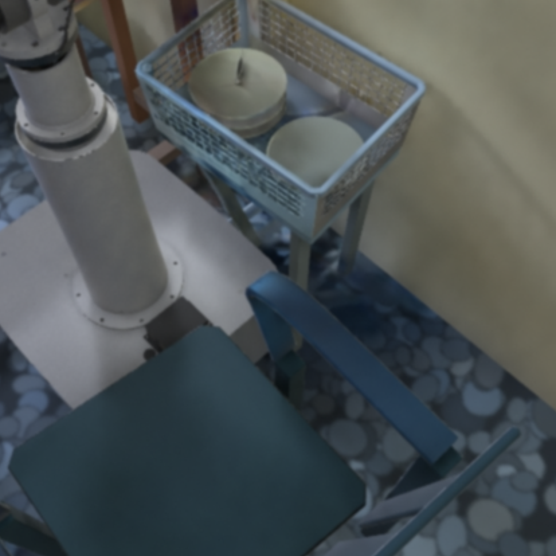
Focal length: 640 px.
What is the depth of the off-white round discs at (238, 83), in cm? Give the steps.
True span ≈ 20.8 cm
Edge pixels: (188, 83), (287, 83)
Span in pixels = 287 − 188 = 99 px
Depth = focal length × true span ÷ span in pixels = 640 × 20.8 ÷ 99 = 134.5 cm
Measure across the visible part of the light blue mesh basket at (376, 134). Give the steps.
True span ≈ 49.6 cm
Edge pixels: (183, 28), (378, 169)
Span in pixels = √((378 − 183)² + (169 − 28)²) = 241 px
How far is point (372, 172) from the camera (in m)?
1.302
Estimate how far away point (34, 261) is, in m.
1.479
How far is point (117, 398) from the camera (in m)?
1.178
